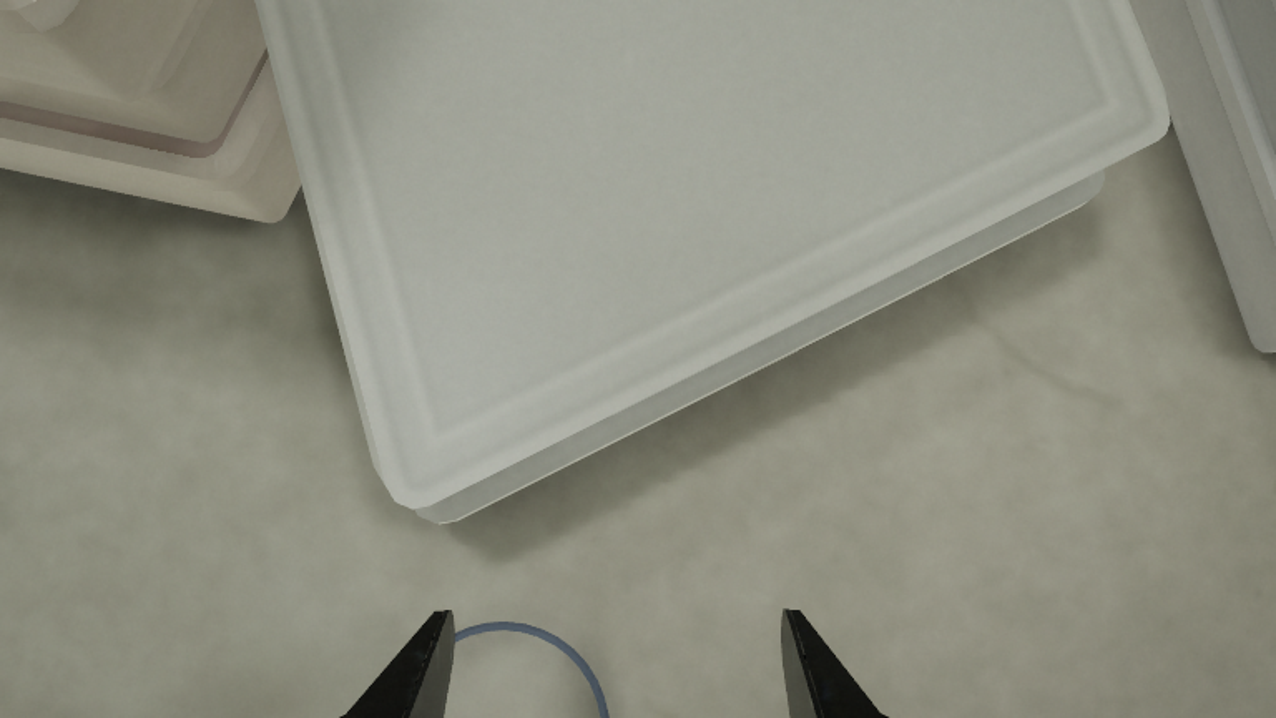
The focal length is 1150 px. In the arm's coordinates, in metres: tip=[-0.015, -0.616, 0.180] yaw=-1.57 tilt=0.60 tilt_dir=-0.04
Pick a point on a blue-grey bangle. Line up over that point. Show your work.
Blue-grey bangle: at (572, 655)
Where the gripper would land: (610, 603)
Offset right in the image ≈ -0.008 m
Offset up in the image ≈ -0.012 m
Image right, in the arm's axes = (cos(yaw), sin(yaw)) = (cos(-1.57), sin(-1.57)) = (0.001, -1.000)
Image up, in the arm's axes = (-sin(yaw), cos(yaw)) = (1.000, 0.001)
Move = offset right × image right + offset up × image up = -0.008 × (0.001, -1.000) + (-0.012) × (1.000, 0.001) = (-0.012, 0.008) m
Target = tip + move = (-0.015, -0.616) + (-0.012, 0.008) = (-0.027, -0.608) m
Distance to move = √((-0.012)² + 0.008²) = 0.014 m
Lined up to begin with (within 0.02 m)? 0.014 < 0.02, so yes
